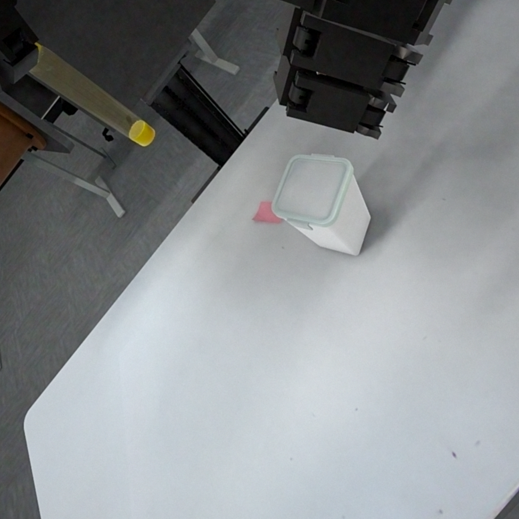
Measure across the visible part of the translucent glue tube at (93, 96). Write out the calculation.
True size ≈ 2.3 cm
Opposite edges: (85, 109), (100, 87)
Apparent size = sqrt((100 - 85)^2 + (109 - 87)^2) = 27 px
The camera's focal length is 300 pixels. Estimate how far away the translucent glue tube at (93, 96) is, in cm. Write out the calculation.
Distance = focal length * true size / apparent size = 300 * 2.3 / 27 = 25.6 cm
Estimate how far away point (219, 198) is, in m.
0.75
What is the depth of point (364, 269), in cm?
53.0
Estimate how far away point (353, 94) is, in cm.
18.9
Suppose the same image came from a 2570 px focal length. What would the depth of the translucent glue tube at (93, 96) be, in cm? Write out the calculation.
Distance = focal length * true size / apparent size = 2570 * 2.3 / 27 = 218.9 cm
